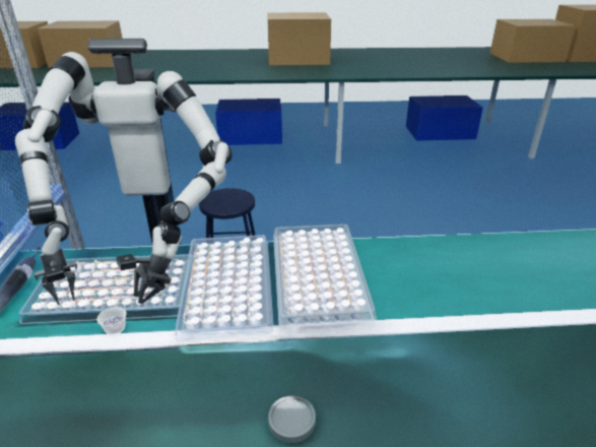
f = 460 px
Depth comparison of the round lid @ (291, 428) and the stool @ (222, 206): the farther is the stool.
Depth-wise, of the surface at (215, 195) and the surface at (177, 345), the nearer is the surface at (177, 345).
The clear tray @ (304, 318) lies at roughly 1.20m from the camera.
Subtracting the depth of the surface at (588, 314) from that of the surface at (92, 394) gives -0.20m.
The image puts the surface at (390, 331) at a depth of 1.23m.
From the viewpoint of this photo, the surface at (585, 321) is 1.26m away.
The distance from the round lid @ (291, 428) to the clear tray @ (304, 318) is 0.29m.
